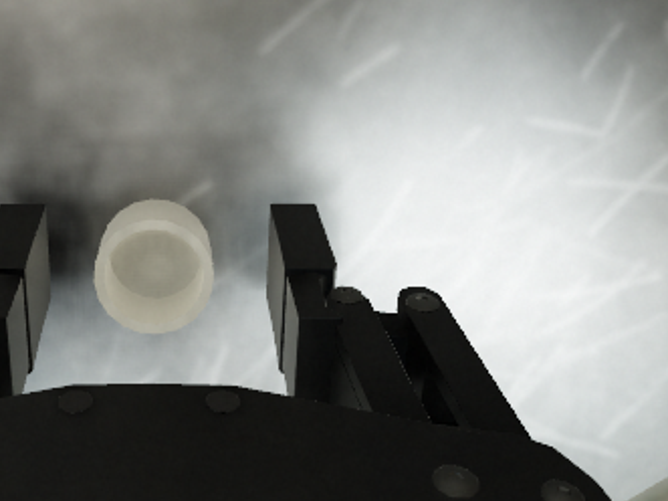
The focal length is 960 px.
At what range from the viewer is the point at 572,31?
0.163 m

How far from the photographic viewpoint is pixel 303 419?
0.105 metres

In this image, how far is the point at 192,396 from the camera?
0.348ft

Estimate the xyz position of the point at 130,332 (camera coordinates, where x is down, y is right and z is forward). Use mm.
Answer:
(14, -35, 166)

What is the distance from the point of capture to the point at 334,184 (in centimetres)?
16.4

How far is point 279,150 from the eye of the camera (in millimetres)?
161

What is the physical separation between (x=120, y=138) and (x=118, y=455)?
0.237 ft

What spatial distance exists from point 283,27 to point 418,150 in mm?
31

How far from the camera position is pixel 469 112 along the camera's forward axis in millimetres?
164

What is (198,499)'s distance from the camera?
0.093 metres

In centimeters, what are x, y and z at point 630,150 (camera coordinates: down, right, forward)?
(-1.7, 4.9, 17.0)

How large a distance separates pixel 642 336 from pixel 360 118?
0.064 m

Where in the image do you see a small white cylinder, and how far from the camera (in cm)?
(174, 261), 16.2 cm

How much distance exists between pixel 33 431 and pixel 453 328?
0.188 feet

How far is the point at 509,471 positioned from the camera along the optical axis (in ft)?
0.331
